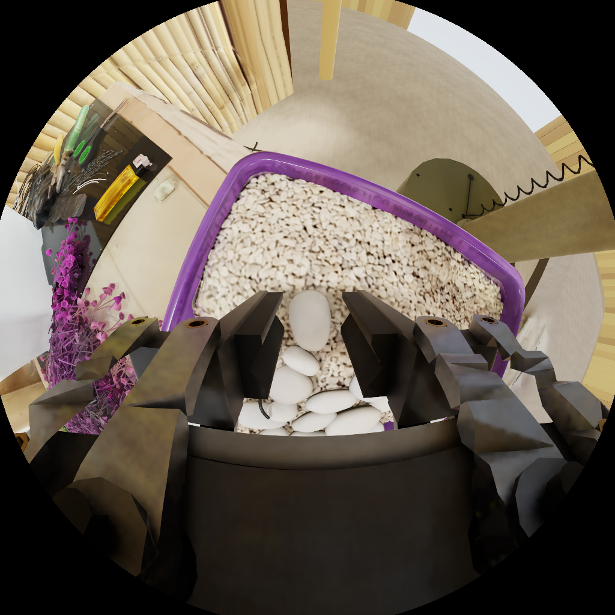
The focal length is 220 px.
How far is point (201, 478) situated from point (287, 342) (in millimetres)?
111

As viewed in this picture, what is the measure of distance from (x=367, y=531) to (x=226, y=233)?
0.136 metres

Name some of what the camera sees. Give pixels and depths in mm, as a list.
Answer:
- purple tray (237, 173): 111 mm
- oval white pebble (314, 331): 109 mm

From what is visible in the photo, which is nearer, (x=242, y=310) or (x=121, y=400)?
(x=242, y=310)

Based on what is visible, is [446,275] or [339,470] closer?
[339,470]

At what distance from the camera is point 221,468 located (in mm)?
18

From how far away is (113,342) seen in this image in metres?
0.036

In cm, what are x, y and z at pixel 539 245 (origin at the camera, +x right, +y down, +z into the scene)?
(51.6, -13.7, 27.8)

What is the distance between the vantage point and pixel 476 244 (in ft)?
0.368

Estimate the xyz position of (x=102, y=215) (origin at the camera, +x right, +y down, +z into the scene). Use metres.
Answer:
(-0.210, -0.094, 0.141)

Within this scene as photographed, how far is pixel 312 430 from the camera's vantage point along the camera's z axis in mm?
127

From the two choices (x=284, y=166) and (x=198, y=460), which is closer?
(x=198, y=460)

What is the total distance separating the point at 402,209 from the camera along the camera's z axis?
11.4 cm

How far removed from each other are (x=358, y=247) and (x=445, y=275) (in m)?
0.066

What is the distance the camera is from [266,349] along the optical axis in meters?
0.078

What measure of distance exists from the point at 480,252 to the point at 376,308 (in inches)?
4.16

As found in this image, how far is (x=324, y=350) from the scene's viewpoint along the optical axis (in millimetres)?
125

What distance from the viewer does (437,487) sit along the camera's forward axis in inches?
0.56
